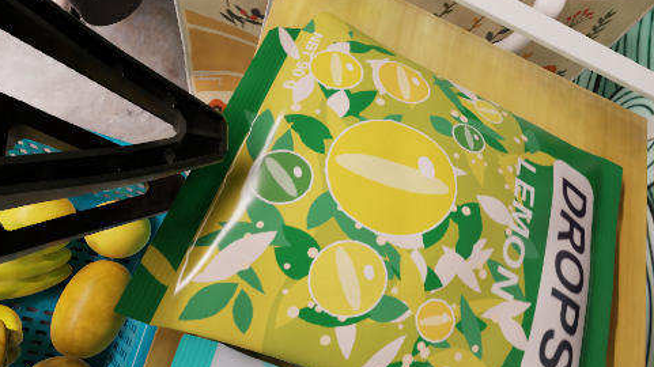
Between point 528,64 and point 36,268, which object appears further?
point 36,268

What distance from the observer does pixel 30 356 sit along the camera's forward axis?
1.249ft

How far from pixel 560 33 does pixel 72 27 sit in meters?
0.170

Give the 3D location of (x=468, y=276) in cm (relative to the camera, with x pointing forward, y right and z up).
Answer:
(12.8, 4.4, -2.9)

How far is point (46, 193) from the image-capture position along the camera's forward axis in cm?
9.6

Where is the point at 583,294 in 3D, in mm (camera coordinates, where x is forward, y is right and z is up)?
(148, 94, -41)

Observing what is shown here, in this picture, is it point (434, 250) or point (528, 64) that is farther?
point (528, 64)

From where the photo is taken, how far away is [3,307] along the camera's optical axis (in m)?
0.351

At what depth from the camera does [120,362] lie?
33.5 centimetres

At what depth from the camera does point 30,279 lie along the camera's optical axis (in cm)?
37.0

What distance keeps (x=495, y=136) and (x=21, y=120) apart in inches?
6.68

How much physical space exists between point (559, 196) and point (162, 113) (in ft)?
0.454

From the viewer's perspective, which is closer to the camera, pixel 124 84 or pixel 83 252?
pixel 124 84

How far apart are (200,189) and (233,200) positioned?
0.011 m

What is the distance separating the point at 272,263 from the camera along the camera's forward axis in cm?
12.2

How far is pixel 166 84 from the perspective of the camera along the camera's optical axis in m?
0.117

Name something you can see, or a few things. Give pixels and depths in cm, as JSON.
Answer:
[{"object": "yellow brown oval fruit", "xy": [74, 324], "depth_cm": 34.8}]

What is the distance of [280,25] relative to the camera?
161 millimetres
